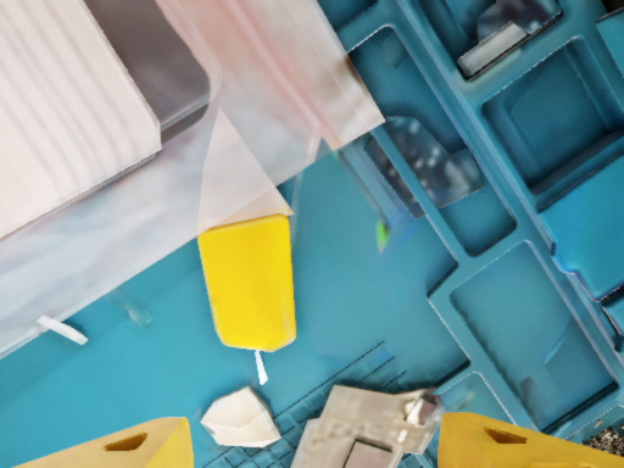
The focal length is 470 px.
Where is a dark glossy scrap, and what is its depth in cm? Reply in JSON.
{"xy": [531, 12], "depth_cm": 13.8}
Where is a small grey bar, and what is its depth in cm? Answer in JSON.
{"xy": [511, 34], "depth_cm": 14.1}
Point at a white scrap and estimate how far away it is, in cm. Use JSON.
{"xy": [252, 423], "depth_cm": 15.8}
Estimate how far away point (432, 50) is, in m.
0.14
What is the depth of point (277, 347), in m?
0.15
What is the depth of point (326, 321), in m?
0.16
